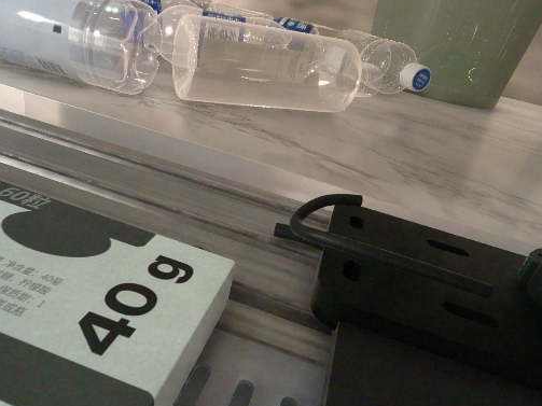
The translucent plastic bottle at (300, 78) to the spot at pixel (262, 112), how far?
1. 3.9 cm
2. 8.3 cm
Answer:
1
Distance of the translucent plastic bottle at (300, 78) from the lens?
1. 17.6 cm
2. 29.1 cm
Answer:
2
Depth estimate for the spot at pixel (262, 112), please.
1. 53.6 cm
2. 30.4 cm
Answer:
2
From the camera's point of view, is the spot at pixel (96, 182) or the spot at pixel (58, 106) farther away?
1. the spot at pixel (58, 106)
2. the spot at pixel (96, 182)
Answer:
1
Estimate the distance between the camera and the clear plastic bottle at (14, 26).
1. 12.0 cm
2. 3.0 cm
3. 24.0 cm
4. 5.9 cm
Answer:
3
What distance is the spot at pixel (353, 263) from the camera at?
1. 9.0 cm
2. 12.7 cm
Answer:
2
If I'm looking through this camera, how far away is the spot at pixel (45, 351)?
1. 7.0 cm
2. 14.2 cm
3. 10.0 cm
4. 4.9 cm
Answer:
1
